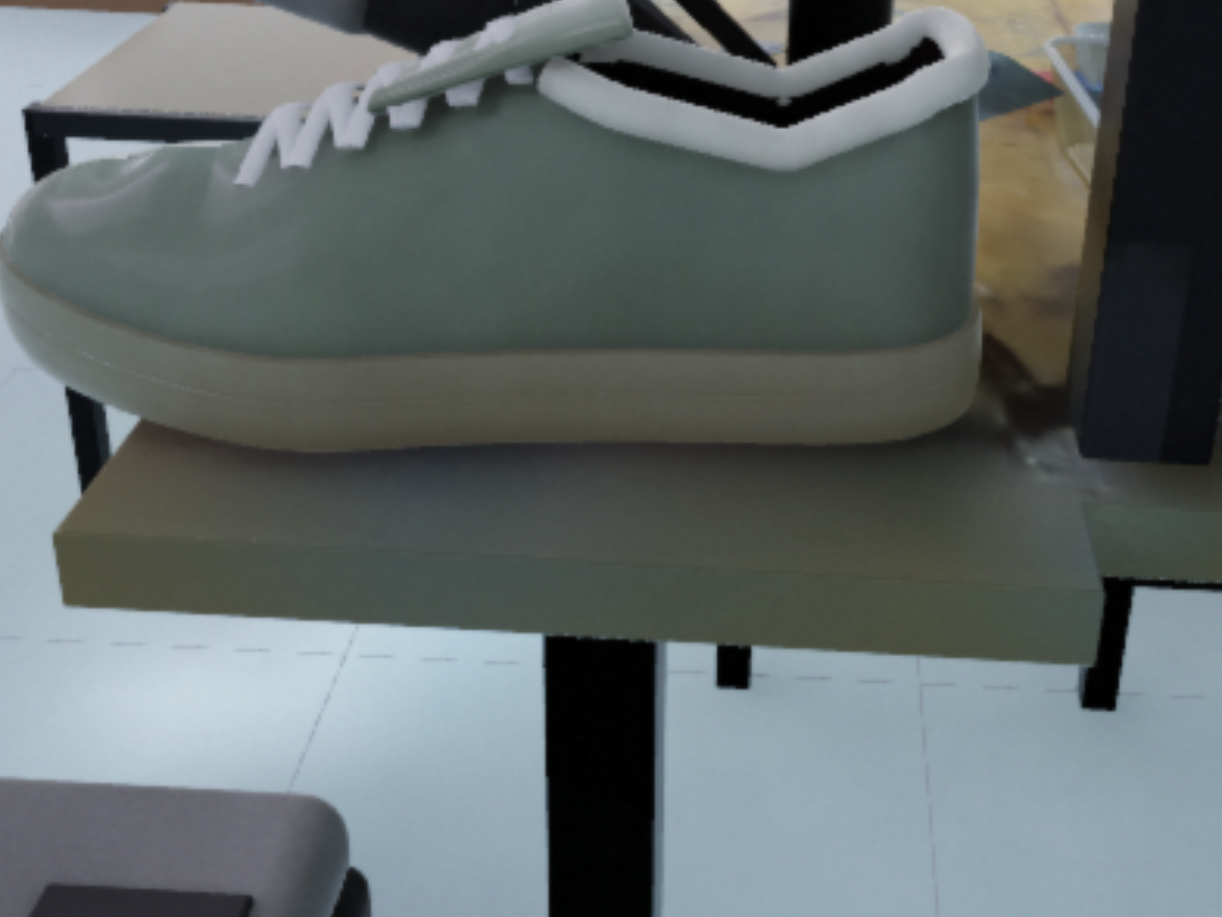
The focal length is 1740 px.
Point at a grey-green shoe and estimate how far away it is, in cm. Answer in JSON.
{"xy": [503, 229], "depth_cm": 44.0}
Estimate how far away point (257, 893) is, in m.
1.243
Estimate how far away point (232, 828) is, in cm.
130.3
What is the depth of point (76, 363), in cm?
46.1
